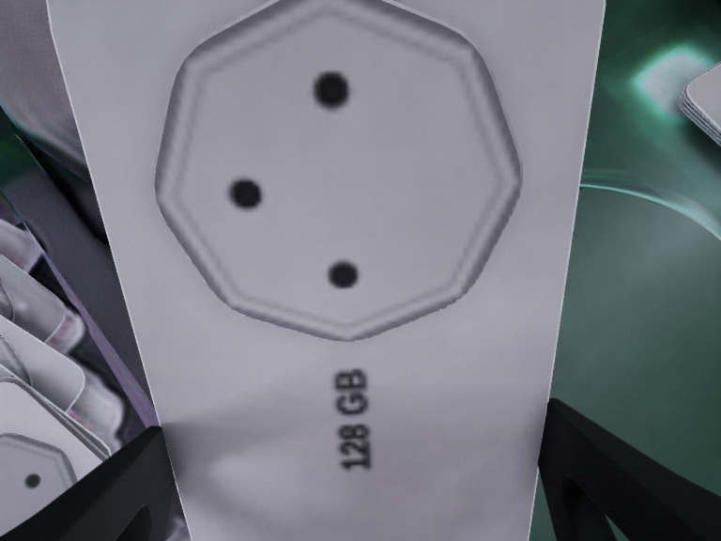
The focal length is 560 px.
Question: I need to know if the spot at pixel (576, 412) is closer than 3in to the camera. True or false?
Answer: false

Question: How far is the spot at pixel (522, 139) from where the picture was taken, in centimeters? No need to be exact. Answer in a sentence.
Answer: From where the picture was taken, the spot at pixel (522, 139) is about 8cm away.

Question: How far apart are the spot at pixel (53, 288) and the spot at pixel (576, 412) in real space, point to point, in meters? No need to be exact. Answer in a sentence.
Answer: As the crow flies, the spot at pixel (53, 288) to the spot at pixel (576, 412) is 0.23m.

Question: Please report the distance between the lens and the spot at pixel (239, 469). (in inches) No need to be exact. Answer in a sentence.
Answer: The spot at pixel (239, 469) is at a depth of 4in.

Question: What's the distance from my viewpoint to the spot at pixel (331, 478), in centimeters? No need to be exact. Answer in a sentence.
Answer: The spot at pixel (331, 478) sits 12cm from the camera.

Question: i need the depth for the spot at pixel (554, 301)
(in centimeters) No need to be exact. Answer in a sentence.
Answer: From the lens, the spot at pixel (554, 301) is about 10cm away.

